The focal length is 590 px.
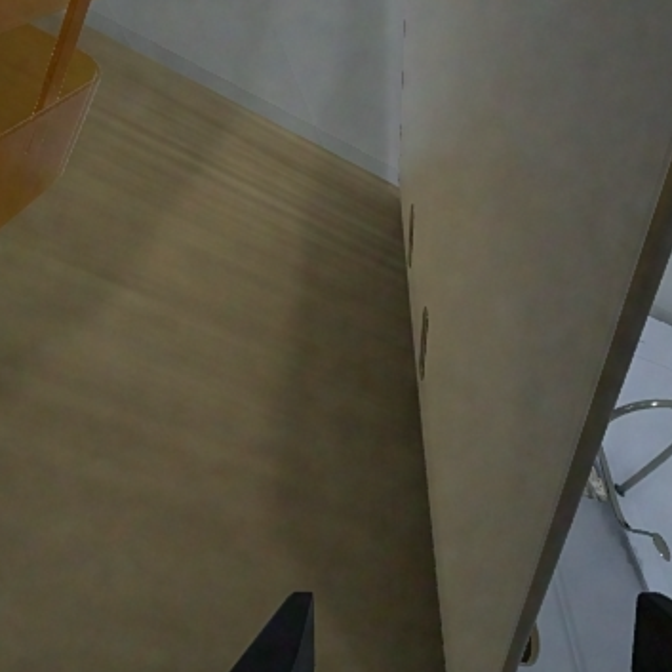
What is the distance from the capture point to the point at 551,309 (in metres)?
0.08

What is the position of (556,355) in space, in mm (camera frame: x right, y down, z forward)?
(30, 2, 78)

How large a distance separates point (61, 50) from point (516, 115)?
18.1cm

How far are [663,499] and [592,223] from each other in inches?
12.85

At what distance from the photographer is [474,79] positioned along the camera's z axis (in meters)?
0.13

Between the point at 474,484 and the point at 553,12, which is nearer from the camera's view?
the point at 553,12

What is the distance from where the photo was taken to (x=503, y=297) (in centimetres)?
10.6

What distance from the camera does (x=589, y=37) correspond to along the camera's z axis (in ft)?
0.20

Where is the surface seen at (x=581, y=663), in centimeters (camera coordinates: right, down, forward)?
(9.6, 12.3, 24.3)

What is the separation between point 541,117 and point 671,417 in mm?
386

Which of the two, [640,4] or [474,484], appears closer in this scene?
[640,4]

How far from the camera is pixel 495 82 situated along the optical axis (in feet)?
0.35

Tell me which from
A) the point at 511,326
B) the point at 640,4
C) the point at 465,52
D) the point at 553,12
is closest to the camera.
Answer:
the point at 640,4

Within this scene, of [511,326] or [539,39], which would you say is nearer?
[539,39]

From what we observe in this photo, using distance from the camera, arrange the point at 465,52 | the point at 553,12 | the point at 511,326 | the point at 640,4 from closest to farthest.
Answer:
the point at 640,4 < the point at 553,12 < the point at 511,326 < the point at 465,52

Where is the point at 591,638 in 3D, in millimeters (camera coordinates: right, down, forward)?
(104, 119, 252)

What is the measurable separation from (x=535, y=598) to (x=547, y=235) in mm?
57

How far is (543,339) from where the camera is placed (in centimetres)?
8.3

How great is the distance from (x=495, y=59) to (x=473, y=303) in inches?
2.18

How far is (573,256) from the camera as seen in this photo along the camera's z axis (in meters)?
0.07

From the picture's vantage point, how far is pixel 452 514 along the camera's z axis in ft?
0.59

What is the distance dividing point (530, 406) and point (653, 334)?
0.45 meters

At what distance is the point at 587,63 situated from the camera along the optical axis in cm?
6.1
